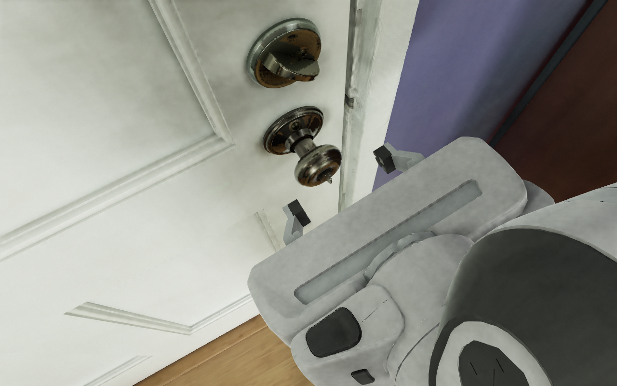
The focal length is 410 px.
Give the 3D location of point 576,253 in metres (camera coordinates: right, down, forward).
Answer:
(0.071, 0.016, 0.109)

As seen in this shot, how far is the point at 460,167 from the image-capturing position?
288 millimetres

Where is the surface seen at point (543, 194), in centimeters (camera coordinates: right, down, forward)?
(15.2, 0.1, 26.7)

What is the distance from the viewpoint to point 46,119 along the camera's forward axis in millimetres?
283

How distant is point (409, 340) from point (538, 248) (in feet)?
0.358

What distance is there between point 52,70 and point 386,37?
24.2cm

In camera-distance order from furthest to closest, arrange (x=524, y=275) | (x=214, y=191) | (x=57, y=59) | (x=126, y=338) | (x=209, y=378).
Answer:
1. (x=209, y=378)
2. (x=126, y=338)
3. (x=214, y=191)
4. (x=57, y=59)
5. (x=524, y=275)

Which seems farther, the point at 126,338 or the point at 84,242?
the point at 126,338

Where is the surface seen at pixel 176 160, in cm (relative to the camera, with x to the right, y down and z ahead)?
(-12.3, -3.0, 38.5)

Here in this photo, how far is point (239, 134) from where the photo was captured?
0.383m

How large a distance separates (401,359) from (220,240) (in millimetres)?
455

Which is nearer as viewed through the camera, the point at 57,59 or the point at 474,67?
the point at 57,59

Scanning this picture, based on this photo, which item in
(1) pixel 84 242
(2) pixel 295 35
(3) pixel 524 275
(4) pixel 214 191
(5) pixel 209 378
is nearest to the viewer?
(3) pixel 524 275

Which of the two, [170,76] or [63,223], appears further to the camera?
[63,223]

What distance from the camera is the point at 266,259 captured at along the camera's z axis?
303 mm

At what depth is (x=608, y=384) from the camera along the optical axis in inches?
3.78

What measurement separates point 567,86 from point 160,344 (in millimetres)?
923

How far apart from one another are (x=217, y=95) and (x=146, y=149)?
9.0 cm

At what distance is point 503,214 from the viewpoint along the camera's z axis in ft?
0.842

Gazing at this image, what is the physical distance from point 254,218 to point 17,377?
487mm

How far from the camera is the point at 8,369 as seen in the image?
63.5cm

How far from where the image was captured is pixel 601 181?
62.7 centimetres

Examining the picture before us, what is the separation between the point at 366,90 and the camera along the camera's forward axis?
0.397m
